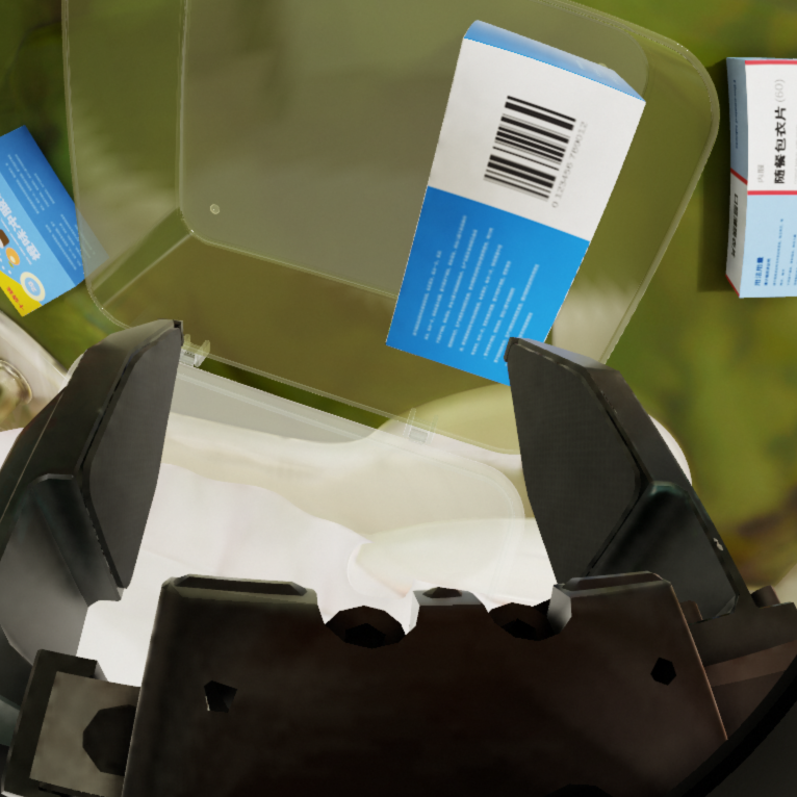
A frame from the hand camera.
Query: distance gripper fingertips→the surface at (792, 220)?
Result: 21.6 cm
